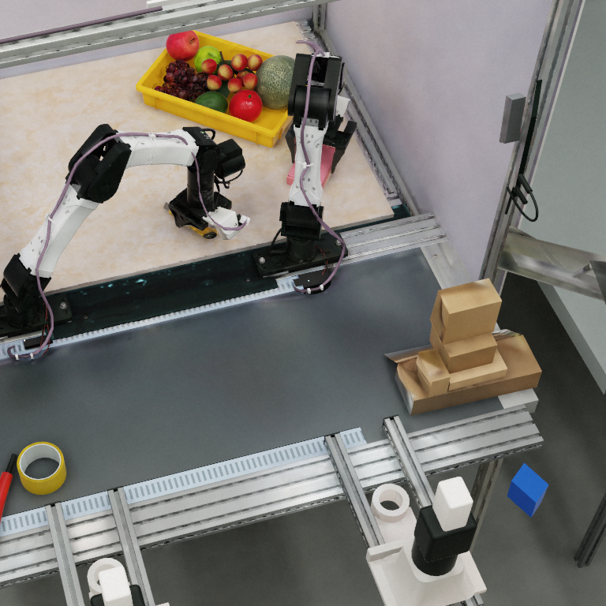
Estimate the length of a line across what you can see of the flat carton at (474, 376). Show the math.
Real size ≈ 11.9 cm
Edge pixels: (450, 390), (503, 360)
Size in pixels = √((503 − 450)² + (390 − 360)²) = 61 px
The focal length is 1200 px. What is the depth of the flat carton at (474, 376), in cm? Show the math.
Distance = focal length × real size / size in pixels = 1200 × 11.9 / 61 = 234.1 cm
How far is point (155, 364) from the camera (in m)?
2.45
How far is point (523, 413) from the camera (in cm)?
236.0
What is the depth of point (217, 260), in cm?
261.8
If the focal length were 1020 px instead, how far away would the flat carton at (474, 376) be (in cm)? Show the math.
Distance = focal length × real size / size in pixels = 1020 × 11.9 / 61 = 199.0 cm
